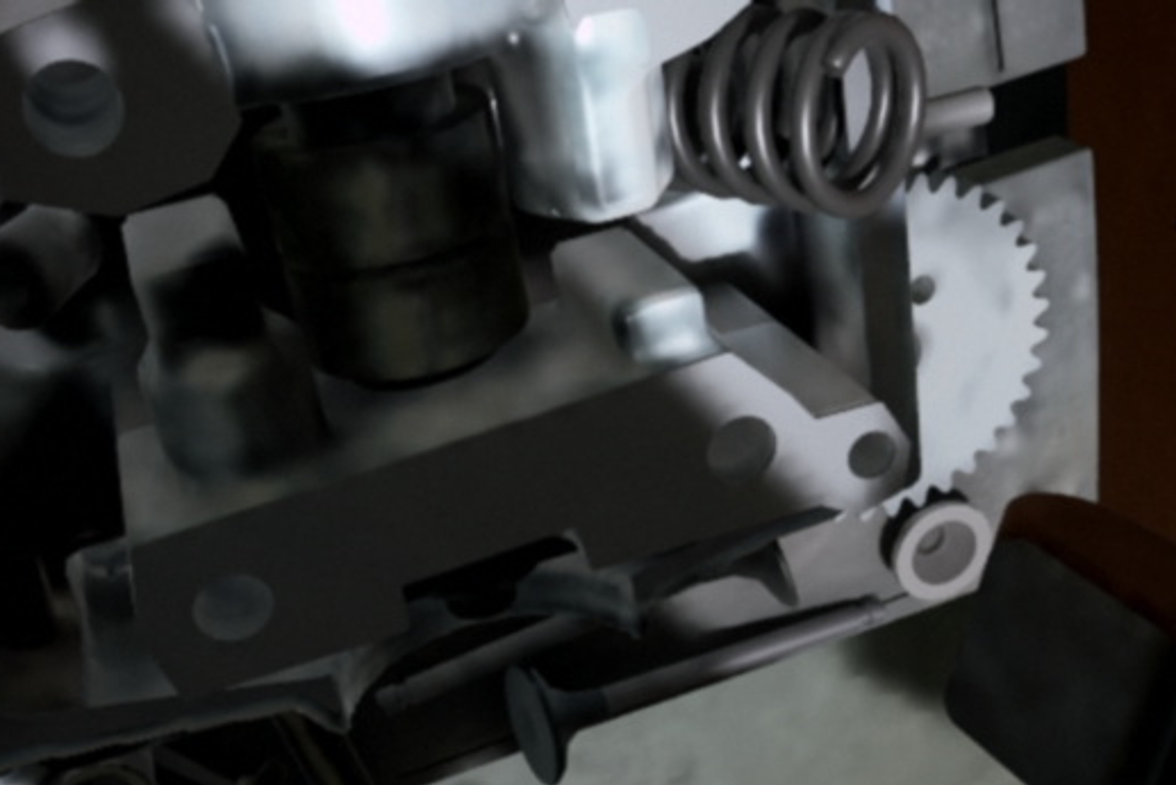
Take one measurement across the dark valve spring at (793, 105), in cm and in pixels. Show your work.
Actual size: about 2.2 cm
Opposite edges: (788, 208), (798, 7)
Size in pixels = sqrt((798 - 788)^2 + (208 - 7)^2) = 201 px
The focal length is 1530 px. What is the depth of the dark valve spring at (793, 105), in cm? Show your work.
Distance = focal length * actual size / size in pixels = 1530 * 2.2 / 201 = 16.7 cm
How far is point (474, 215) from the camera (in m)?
0.160
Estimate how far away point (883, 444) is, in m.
0.177
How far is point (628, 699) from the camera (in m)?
0.289
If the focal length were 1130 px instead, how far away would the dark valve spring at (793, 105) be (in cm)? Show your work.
Distance = focal length * actual size / size in pixels = 1130 * 2.2 / 201 = 12.4 cm
